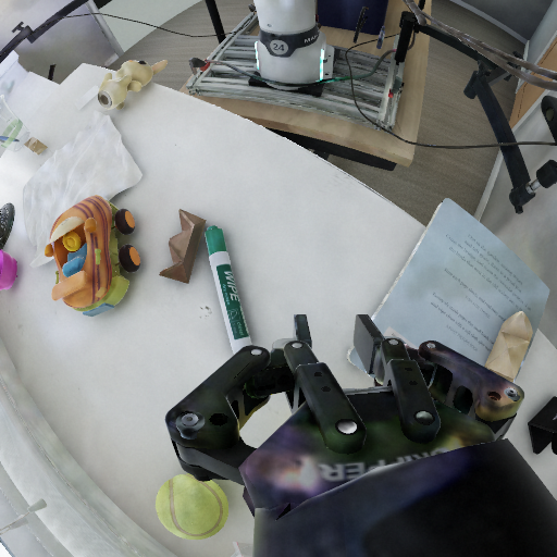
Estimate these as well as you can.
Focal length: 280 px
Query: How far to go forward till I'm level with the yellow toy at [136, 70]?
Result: about 20.1 centimetres
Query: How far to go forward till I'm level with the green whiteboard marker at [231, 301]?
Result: about 5.5 centimetres
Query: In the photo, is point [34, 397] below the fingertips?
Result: yes
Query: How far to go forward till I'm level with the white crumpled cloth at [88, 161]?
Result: about 16.5 centimetres
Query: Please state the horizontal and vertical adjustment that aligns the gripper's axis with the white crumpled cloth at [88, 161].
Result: left: 28.6 centimetres / up: 14.8 centimetres
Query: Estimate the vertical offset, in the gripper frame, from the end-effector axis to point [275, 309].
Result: down: 1.3 centimetres
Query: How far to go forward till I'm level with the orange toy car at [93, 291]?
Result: about 4.0 centimetres
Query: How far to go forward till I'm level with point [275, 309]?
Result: about 6.5 centimetres
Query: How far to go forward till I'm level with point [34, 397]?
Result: about 3.2 centimetres
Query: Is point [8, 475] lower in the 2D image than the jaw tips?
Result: yes
